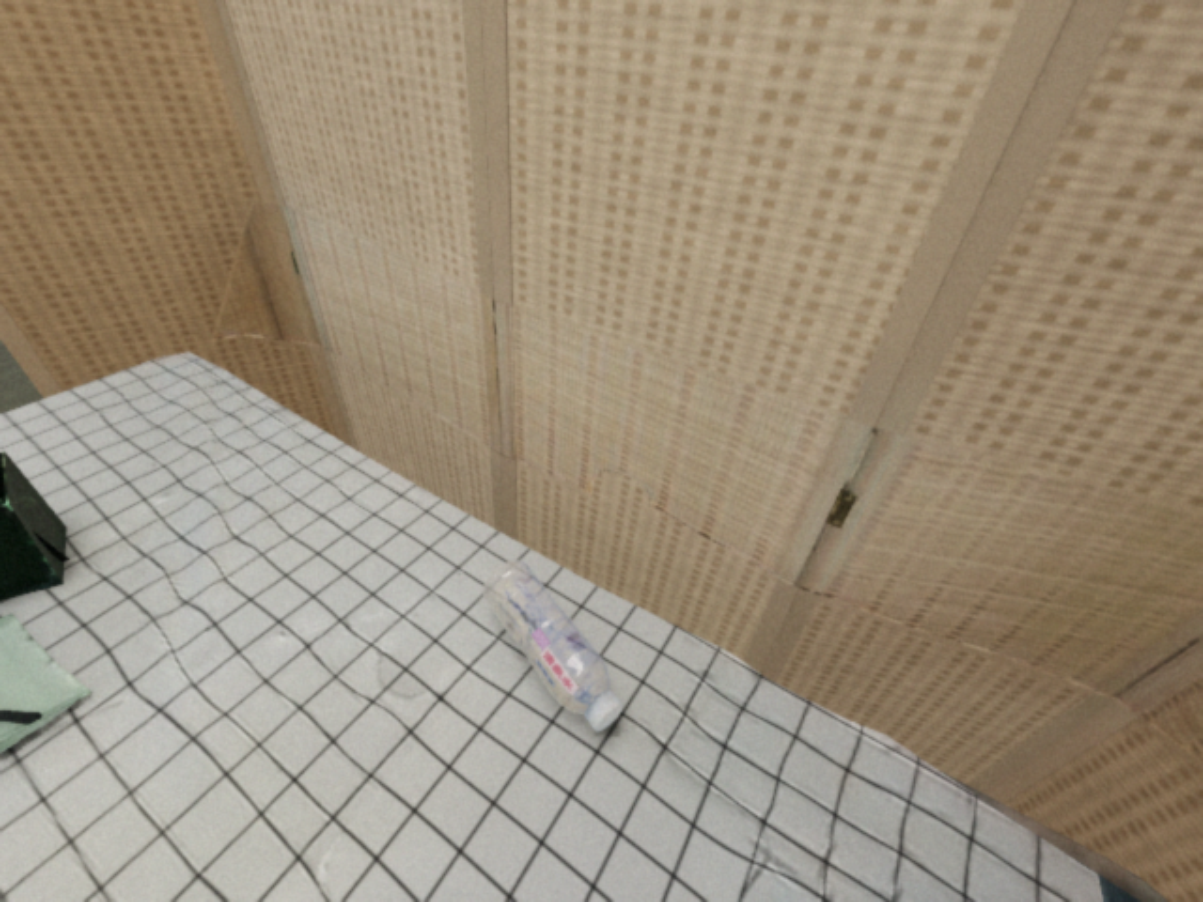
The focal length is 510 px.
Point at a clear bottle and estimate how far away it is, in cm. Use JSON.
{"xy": [529, 600], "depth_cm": 50.4}
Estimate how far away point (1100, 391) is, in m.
0.478
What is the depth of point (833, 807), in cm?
43.2
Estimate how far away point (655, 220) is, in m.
0.556
